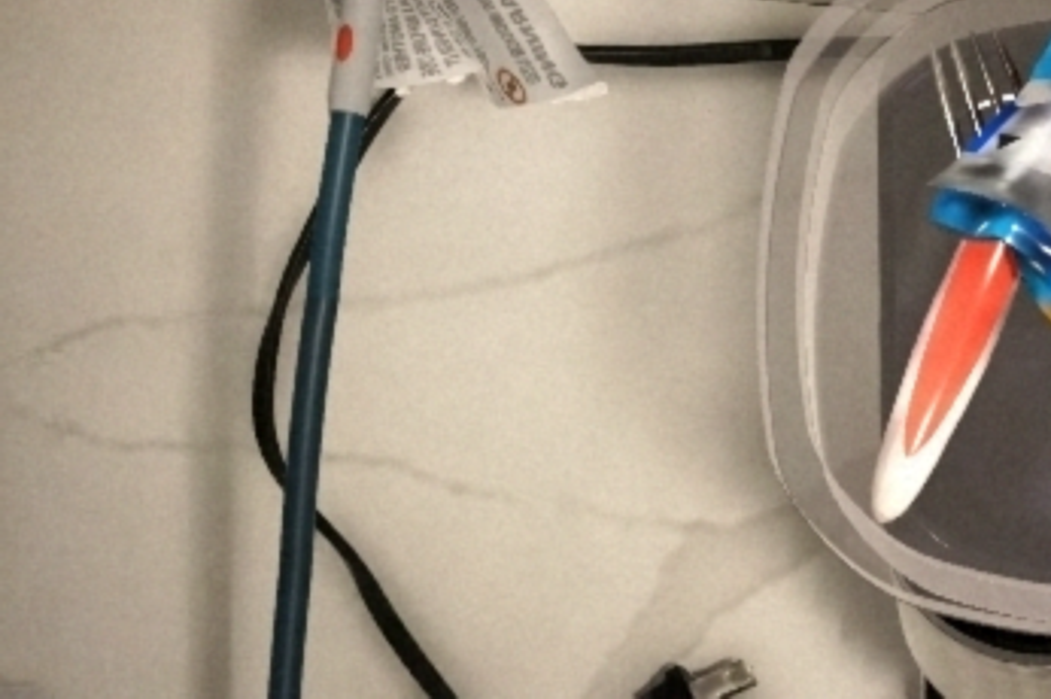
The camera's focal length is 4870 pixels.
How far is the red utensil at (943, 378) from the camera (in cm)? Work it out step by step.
True size ≈ 1.7 cm
Edges: (908, 363), (974, 391)
Apparent size = sqrt((974 - 908)^2 + (391 - 363)^2) = 72 px
Depth = focal length * true size / apparent size = 4870 * 1.7 / 72 = 115.0 cm
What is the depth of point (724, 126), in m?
1.436
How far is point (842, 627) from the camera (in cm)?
138.3
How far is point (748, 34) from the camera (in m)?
1.445
